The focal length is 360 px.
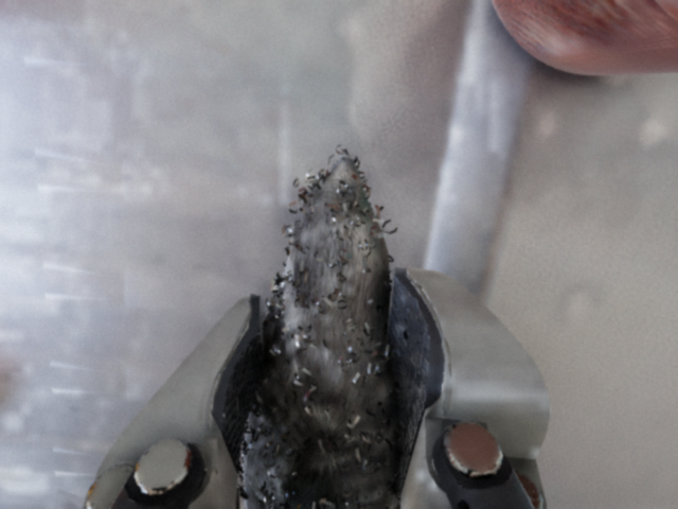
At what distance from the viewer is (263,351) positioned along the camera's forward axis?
0.091 metres

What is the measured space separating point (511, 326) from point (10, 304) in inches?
7.58

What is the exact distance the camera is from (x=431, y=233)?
137mm

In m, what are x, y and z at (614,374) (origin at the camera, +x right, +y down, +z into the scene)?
(0.106, 0.046, 0.140)

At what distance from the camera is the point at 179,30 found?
0.120 metres

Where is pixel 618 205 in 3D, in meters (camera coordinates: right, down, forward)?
(0.096, -0.017, 0.125)

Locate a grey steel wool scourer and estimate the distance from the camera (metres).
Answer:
[337, 391], 0.079 metres

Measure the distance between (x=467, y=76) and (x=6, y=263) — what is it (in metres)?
0.181

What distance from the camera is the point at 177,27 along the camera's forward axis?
0.393 ft

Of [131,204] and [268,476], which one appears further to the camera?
[131,204]

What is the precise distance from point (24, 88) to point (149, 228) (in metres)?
0.061

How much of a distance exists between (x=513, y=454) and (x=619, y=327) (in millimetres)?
103

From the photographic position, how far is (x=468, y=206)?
129 millimetres

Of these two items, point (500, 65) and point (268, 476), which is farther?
point (500, 65)

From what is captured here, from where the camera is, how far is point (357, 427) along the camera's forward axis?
8.1cm

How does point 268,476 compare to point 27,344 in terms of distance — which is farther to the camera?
point 27,344

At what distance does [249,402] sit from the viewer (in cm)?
8.9

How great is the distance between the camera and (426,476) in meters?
0.056
